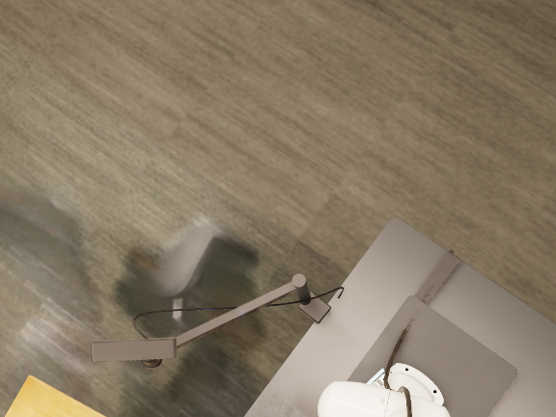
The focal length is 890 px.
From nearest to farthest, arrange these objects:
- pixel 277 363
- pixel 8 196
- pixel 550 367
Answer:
pixel 550 367
pixel 277 363
pixel 8 196

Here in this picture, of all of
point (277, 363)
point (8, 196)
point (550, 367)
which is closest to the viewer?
point (550, 367)

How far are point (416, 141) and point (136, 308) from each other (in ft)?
3.705

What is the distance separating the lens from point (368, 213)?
10.060 feet

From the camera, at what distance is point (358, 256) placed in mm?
3025

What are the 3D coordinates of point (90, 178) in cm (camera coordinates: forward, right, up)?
(320.3, -67.1, 10.9)

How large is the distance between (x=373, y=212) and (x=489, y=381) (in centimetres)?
110.3

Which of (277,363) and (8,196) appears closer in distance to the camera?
(277,363)

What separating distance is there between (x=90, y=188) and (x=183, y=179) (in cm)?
33.8

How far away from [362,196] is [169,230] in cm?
68.2

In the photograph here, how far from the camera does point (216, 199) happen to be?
10.282ft

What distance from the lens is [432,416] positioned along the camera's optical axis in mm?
1640

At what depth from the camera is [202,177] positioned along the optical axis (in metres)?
3.164

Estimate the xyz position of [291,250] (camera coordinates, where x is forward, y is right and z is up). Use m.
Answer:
(3.053, 0.048, -0.144)

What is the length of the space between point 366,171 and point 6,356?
54.44 inches

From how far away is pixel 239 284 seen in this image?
9.957ft

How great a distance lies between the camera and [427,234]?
3.026 m

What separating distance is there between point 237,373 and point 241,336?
0.399ft

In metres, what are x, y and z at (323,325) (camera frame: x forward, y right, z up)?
(2.137, 0.110, -0.281)

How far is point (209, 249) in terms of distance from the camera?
3.082m

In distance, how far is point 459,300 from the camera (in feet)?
6.953

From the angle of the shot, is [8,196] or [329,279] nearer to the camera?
[329,279]
